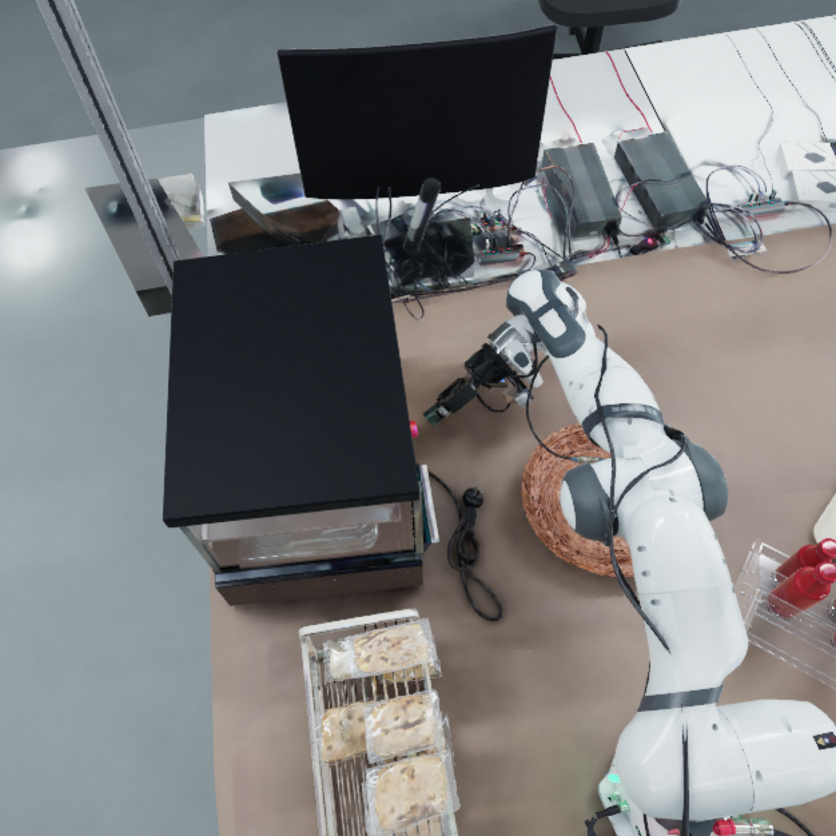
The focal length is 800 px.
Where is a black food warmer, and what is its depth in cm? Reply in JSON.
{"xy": [353, 516], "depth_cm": 118.5}
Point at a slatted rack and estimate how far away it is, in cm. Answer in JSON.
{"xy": [358, 621], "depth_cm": 122.8}
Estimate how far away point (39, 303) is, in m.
2.853
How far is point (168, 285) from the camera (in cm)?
168.5
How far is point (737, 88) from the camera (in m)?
2.039
